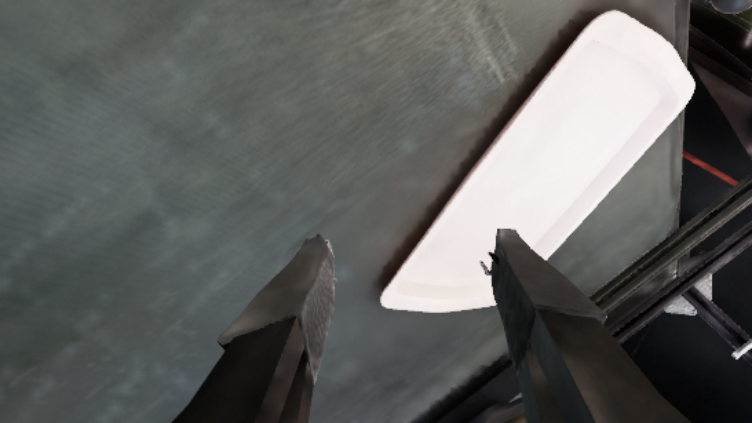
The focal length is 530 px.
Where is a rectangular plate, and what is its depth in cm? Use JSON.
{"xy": [627, 110], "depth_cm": 34.0}
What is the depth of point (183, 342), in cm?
27.7
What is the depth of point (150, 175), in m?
0.200
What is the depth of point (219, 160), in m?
0.211
